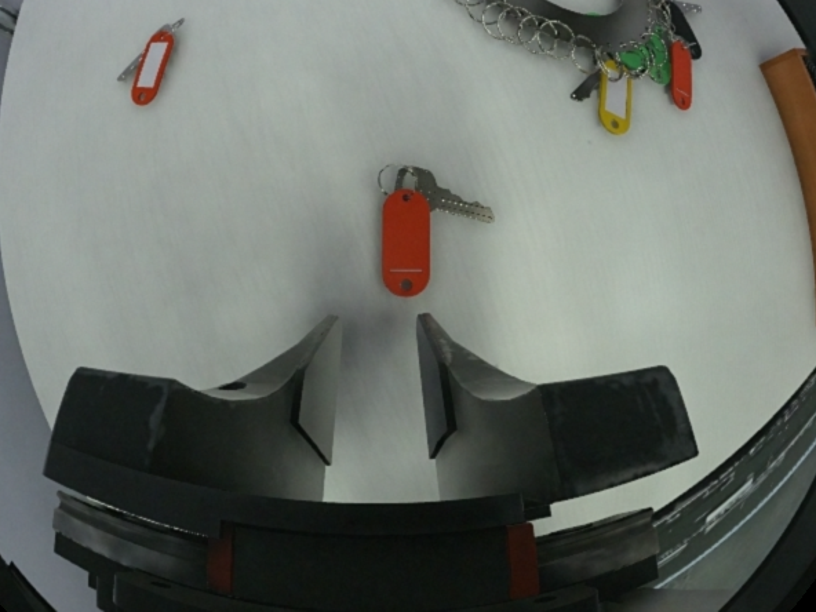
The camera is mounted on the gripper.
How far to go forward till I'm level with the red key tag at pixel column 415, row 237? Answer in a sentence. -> I'd say 3.5 centimeters.
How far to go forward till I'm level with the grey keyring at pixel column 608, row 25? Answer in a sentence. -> I'd say 12.4 centimeters.
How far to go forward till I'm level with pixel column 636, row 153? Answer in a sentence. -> I'd say 7.3 centimeters.
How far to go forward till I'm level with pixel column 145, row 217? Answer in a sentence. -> I'd say 5.5 centimeters.
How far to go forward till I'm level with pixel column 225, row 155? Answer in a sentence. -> I'd say 7.5 centimeters.
